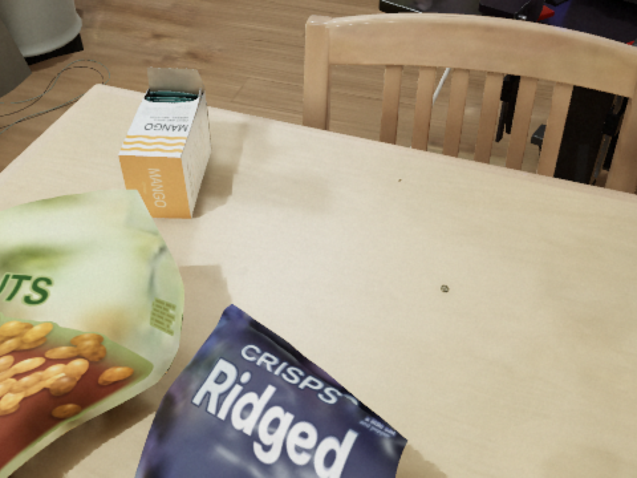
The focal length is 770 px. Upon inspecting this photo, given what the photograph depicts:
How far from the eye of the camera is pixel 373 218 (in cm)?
87.4

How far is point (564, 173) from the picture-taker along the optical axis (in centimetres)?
122.1

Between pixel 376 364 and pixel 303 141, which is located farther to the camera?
pixel 303 141

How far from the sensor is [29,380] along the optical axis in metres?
0.612

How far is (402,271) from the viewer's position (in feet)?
2.664

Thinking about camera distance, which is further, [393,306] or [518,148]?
[518,148]

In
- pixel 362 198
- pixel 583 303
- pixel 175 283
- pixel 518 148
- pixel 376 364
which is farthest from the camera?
pixel 518 148

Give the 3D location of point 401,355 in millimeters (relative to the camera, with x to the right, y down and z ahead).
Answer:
(79, 110, 731)

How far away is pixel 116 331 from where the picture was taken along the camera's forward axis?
64.9 centimetres

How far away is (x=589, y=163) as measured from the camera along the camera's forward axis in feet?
3.882

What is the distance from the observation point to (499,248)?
83.6 cm

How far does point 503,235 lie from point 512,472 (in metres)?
0.293

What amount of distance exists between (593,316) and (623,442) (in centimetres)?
14.4

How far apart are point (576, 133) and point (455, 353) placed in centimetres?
57.6

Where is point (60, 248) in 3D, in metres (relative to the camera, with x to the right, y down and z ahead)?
(-0.221, 0.009, 0.664)

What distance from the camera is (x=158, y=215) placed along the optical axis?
87.5 cm

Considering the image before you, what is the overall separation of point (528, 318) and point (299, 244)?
0.254 m
